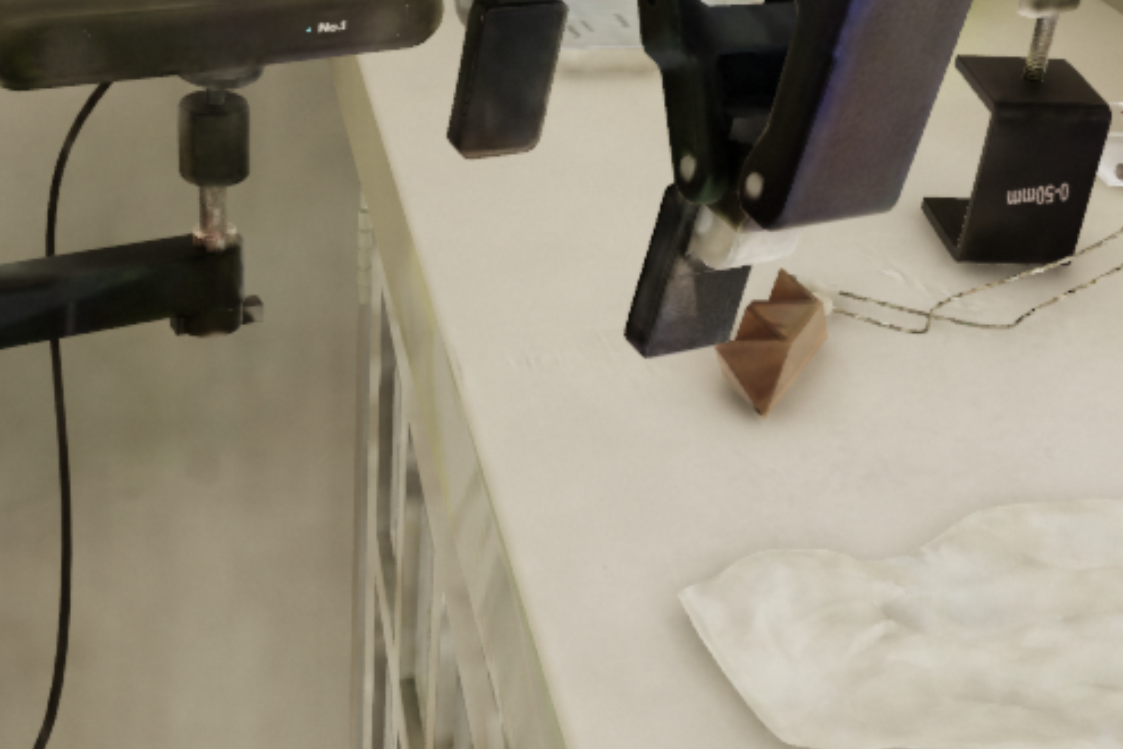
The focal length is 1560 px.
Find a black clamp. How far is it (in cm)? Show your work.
Pixel: (1031, 205)
Opposite edges: (973, 92), (1111, 124)
Apparent span = √((1111 - 973)² + (124 - 92)²) = 142 px
True span ≈ 5.3 cm
Distance = focal length × true span / apparent span = 1560 × 5.3 / 142 = 58.2 cm
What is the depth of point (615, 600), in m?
0.43
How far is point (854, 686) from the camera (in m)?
0.40
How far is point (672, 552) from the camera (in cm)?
45.2
